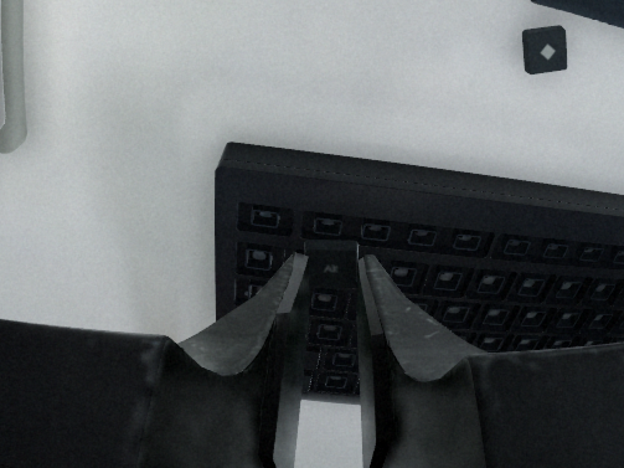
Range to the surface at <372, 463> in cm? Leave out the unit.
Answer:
9.3
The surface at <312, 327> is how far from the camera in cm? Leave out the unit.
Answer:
22.7
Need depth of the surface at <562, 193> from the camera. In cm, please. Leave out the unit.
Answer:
18.3
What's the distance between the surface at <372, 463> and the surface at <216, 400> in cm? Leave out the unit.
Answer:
5.5
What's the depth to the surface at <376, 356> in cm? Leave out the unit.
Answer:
8.7
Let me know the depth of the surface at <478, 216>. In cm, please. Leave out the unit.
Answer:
17.8
